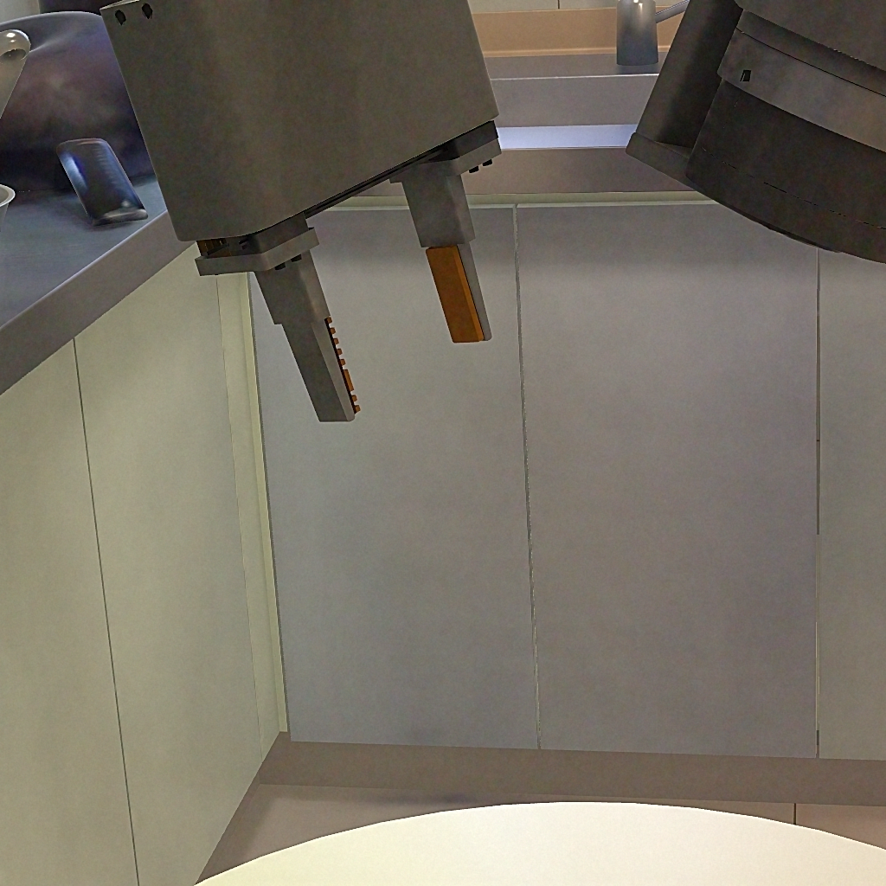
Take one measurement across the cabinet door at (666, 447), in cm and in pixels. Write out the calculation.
True span ≈ 59.4 cm
Opposite edges: (666, 200), (666, 753)
Span in pixels = 753 − 200 = 553 px
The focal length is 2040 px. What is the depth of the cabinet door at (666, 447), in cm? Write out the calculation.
Depth = focal length × true span ÷ span in pixels = 2040 × 59.4 ÷ 553 = 219.1 cm
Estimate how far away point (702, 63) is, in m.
0.58
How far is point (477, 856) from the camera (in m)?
0.30
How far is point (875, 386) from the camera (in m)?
2.00
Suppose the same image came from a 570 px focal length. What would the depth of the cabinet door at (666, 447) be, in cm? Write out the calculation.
Depth = focal length × true span ÷ span in pixels = 570 × 59.4 ÷ 553 = 61.2 cm
